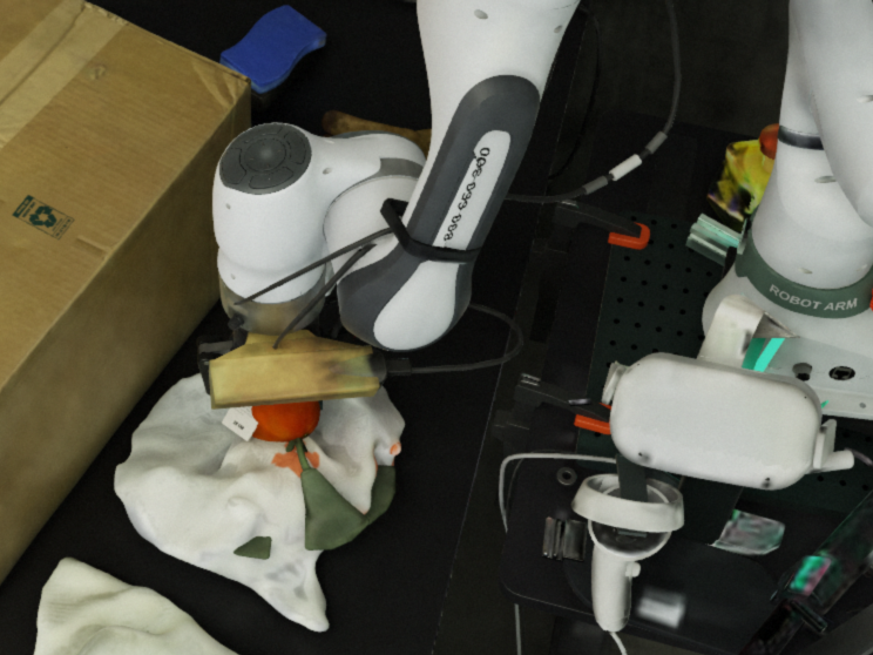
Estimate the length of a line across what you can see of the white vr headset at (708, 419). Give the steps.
Actual span ≈ 14.0 cm
Opposite edges: (634, 462), (785, 375)
Apparent span = √((785 - 634)² + (462 - 375)²) = 174 px
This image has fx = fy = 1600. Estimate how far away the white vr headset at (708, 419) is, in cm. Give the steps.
Depth = focal length × actual span / apparent span = 1600 × 14.0 / 174 = 128.7 cm
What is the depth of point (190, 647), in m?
1.35
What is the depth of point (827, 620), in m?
1.40
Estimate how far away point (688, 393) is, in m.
1.27
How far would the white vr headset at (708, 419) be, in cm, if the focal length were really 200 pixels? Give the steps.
Depth = focal length × actual span / apparent span = 200 × 14.0 / 174 = 16.1 cm
